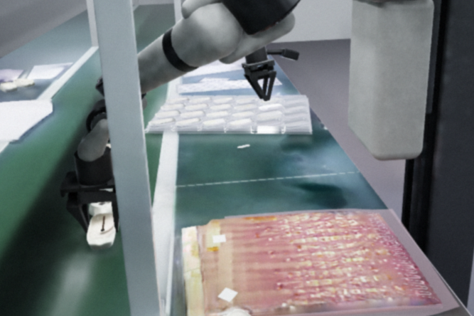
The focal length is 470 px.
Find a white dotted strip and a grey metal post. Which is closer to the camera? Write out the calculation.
White dotted strip: pixel (200, 87), depth ≈ 164.5 cm
Grey metal post: pixel (111, 32), depth ≈ 47.4 cm
Compare the depths: 47.4 < 164.5
Answer: grey metal post
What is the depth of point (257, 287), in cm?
64.7
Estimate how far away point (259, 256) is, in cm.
71.2
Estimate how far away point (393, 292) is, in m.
0.63
